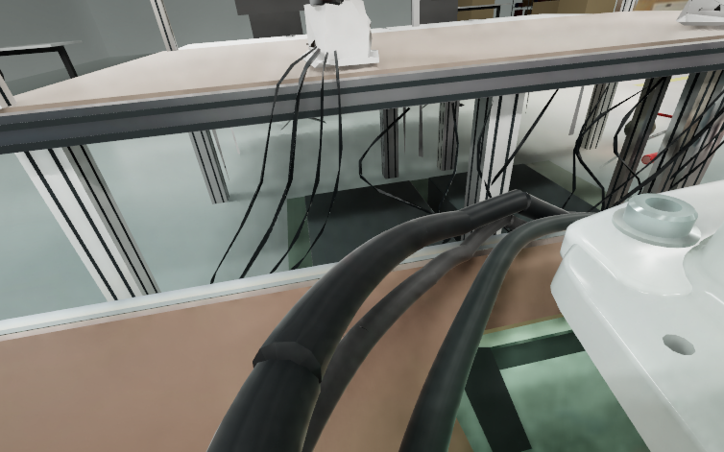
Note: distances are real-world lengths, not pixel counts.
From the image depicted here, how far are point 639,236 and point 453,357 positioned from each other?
0.166 feet

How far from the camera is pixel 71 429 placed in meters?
0.091

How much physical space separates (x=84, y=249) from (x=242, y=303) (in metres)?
0.859

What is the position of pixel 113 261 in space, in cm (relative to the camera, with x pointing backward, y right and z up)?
(-79.8, -57.0, -8.2)

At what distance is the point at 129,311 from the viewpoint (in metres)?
0.131

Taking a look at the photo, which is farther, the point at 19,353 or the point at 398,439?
the point at 19,353

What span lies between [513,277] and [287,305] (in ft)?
0.275

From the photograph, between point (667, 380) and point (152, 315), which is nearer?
point (667, 380)

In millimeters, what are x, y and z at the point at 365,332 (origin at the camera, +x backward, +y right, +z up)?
(-76, 1, -23)

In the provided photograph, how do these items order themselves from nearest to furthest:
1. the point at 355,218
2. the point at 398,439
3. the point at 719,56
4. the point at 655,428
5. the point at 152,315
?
1. the point at 655,428
2. the point at 398,439
3. the point at 152,315
4. the point at 719,56
5. the point at 355,218

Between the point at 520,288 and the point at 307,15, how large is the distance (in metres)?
0.820

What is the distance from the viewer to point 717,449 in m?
0.043

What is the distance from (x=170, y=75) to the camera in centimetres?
82.2

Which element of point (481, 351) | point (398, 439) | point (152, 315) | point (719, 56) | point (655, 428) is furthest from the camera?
point (719, 56)

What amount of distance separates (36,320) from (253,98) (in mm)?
574

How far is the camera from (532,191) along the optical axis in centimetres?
128.2

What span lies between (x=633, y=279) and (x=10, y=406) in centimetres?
16.1

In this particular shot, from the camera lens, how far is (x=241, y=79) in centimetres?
69.5

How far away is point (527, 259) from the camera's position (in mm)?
137

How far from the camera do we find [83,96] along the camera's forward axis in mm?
642

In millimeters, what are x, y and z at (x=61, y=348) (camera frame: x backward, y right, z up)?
(-115, -99, -41)

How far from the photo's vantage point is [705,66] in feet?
2.557

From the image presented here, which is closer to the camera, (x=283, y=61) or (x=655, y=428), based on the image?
(x=655, y=428)
